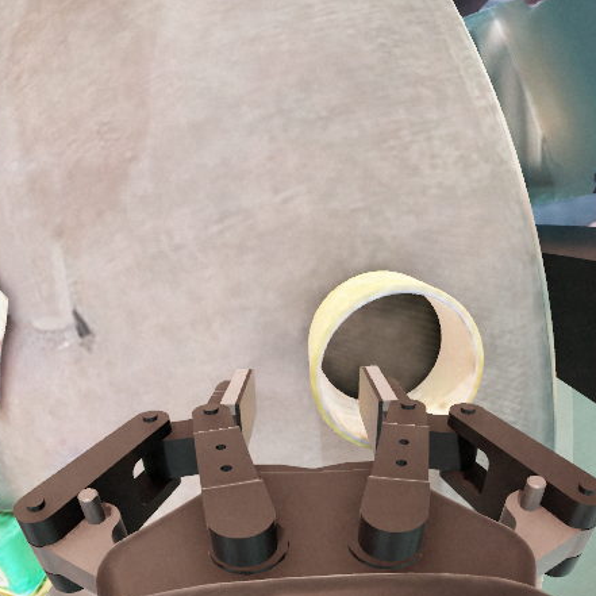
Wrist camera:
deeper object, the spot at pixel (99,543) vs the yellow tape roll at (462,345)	The yellow tape roll at (462,345)
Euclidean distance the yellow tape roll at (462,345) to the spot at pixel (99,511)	17.6 cm
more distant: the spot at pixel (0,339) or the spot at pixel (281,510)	The spot at pixel (0,339)
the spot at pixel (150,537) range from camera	5.8 cm
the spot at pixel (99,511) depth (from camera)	6.7 cm
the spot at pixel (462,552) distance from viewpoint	5.2 cm
